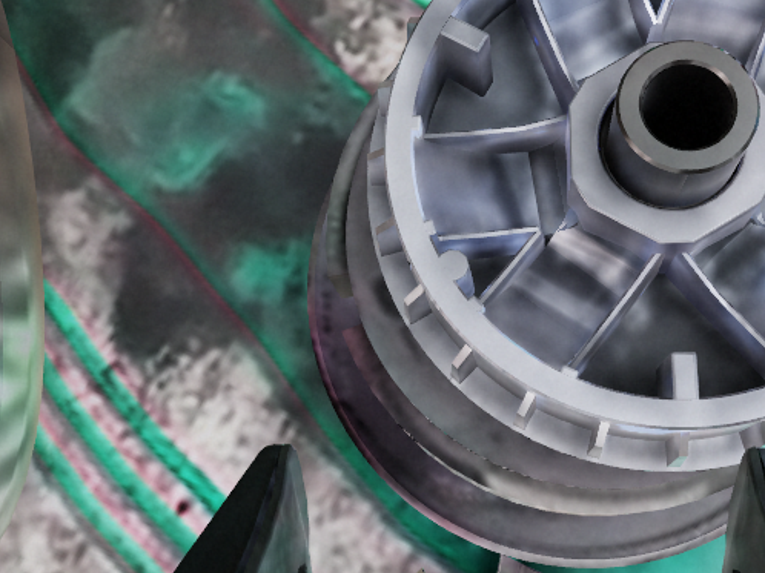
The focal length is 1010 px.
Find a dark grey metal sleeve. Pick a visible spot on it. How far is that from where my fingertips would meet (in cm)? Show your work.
Where the fingertips would meet: pixel (513, 492), depth ≈ 11.0 cm
Dark grey metal sleeve: pixel (690, 129), depth ≈ 19.6 cm
Forward = object depth - fingertip depth = 19.6 - 11.0 = 8.6 cm
Right of the fingertips ≈ 3.6 cm
Down from the fingertips ≈ -5.1 cm
Total distance = √(forward² + right² + down²) = √(8.6² + 3.6² + (-5.1)²) = 10.6 cm
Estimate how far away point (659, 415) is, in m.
0.172
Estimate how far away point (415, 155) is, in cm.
18.7
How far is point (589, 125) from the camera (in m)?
0.186
